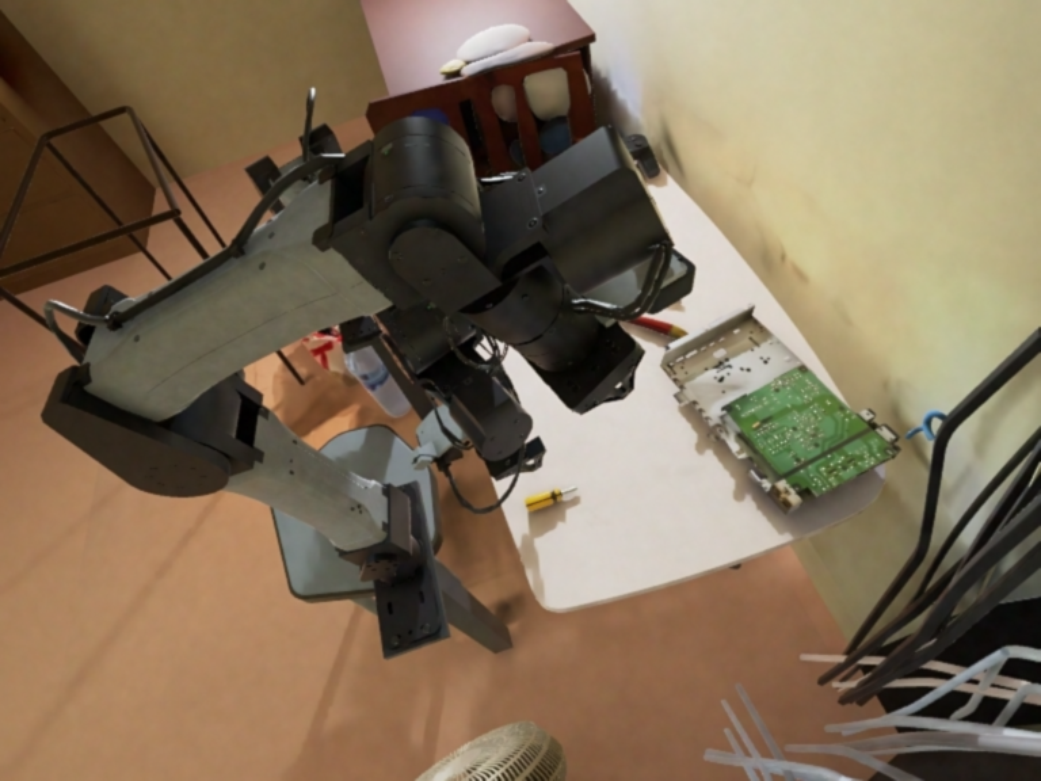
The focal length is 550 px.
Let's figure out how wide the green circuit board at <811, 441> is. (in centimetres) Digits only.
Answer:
14.4
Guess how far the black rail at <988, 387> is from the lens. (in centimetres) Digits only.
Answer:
51.0
